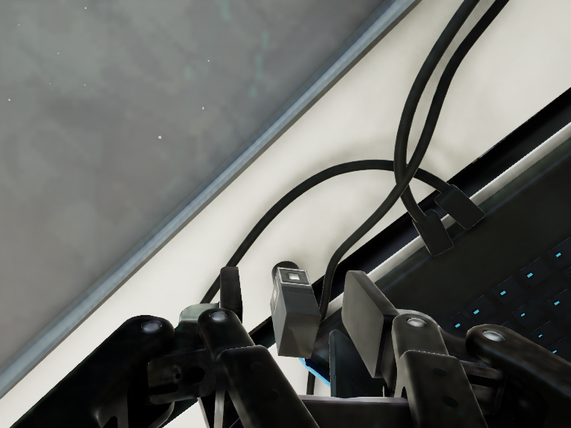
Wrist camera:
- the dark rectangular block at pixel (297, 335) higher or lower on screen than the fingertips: Lower
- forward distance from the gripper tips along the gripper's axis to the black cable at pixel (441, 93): 7.9 cm
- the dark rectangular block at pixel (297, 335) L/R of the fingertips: Right
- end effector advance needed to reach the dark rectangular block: 6.4 cm
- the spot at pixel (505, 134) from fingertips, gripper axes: Right by 14.7 cm / up by 4.7 cm / forward by 11.4 cm
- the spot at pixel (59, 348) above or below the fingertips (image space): Below
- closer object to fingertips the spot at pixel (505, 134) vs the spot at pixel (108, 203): The spot at pixel (108, 203)
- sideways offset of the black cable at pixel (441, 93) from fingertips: Right by 8.7 cm
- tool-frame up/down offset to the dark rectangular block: Down by 6.2 cm
